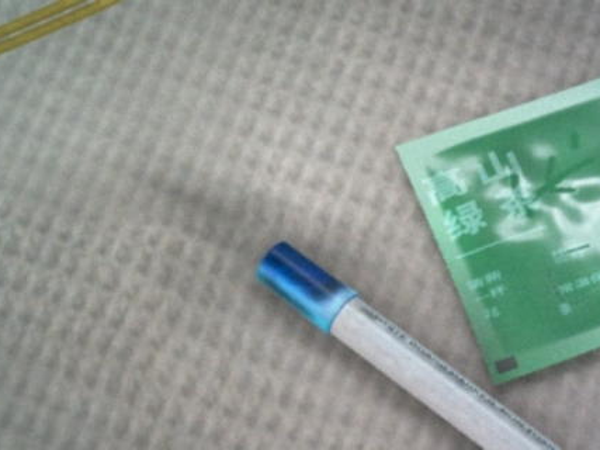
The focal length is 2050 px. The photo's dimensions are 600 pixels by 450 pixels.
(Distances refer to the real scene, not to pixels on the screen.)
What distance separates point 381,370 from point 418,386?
0.015 m

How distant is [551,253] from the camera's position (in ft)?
2.276

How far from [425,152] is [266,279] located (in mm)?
76

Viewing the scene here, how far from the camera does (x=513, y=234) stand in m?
0.699

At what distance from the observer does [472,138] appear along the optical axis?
2.363 feet

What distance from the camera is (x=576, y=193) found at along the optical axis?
0.703 meters

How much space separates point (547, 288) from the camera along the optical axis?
2.261 ft

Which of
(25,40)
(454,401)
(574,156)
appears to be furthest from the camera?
(574,156)

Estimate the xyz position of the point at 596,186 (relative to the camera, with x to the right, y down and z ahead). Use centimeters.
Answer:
(10.2, -1.3, 70.4)

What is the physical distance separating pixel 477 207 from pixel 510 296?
0.035 m

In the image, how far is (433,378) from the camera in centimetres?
66.9

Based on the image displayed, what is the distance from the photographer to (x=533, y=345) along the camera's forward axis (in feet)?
2.243

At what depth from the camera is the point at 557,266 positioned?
0.692m

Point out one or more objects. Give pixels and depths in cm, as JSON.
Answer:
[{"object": "green packet", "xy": [576, 241], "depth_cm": 69.5}]

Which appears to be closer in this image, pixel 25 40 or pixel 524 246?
pixel 25 40

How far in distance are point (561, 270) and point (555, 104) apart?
6.6 cm

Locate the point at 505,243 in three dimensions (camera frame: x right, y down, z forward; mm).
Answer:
(70, 6, 698)

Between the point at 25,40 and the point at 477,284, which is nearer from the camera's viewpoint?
the point at 25,40
